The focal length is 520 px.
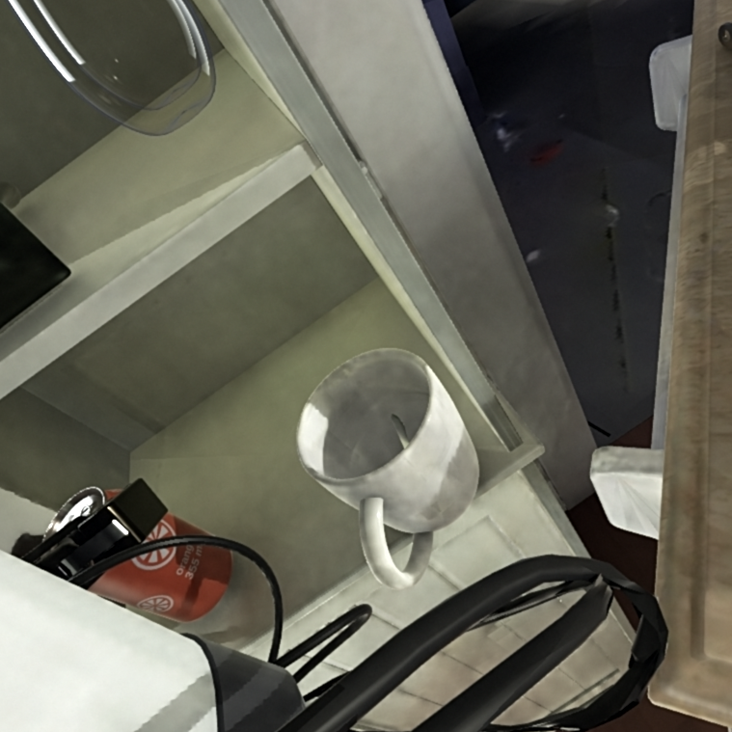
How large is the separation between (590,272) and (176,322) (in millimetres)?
1363

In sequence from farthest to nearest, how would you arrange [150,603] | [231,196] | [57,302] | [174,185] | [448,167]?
1. [448,167]
2. [150,603]
3. [174,185]
4. [57,302]
5. [231,196]

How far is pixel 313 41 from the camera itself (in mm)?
463

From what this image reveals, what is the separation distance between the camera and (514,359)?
794 millimetres

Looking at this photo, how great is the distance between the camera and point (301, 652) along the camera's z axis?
221mm

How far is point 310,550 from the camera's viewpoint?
0.403m

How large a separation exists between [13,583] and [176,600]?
30.5 centimetres

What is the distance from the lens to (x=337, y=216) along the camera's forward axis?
522 millimetres

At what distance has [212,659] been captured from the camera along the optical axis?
0.116 metres

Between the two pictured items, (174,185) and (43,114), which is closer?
(174,185)

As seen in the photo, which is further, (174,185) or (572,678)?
(572,678)

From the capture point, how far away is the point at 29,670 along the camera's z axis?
3.64 inches

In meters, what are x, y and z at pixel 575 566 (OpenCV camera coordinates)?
(0.040, 0.038, 0.097)

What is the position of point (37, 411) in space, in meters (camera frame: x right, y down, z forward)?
(-0.314, 0.044, 0.527)

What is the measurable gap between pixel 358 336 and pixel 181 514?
9.40 inches

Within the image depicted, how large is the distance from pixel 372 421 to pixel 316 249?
0.779 feet

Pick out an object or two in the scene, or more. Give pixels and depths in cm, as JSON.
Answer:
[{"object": "white mug", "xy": [359, 469], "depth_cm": 36.3}]

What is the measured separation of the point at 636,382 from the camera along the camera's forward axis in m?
1.254
